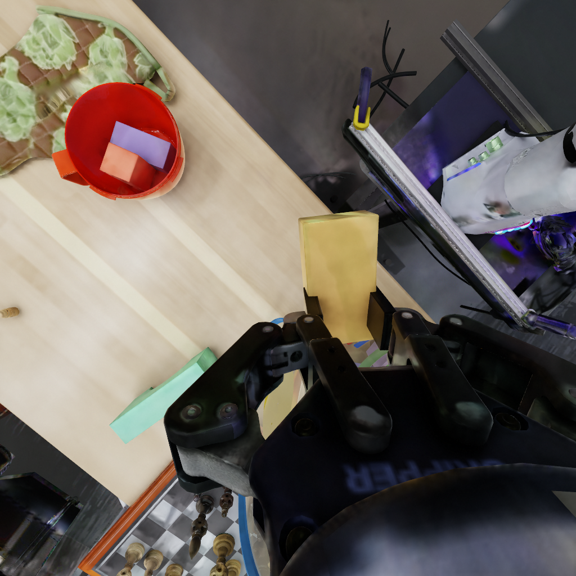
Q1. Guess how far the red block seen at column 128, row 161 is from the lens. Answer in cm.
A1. 35.5 cm

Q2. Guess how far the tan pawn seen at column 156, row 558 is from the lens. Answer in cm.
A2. 46.5 cm

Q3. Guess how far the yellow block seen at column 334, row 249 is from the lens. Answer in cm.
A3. 14.3 cm

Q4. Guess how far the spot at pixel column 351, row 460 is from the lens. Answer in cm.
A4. 6.7 cm

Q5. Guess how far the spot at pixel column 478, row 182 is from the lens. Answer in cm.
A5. 49.4 cm

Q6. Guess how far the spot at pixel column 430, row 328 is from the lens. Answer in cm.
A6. 12.5 cm

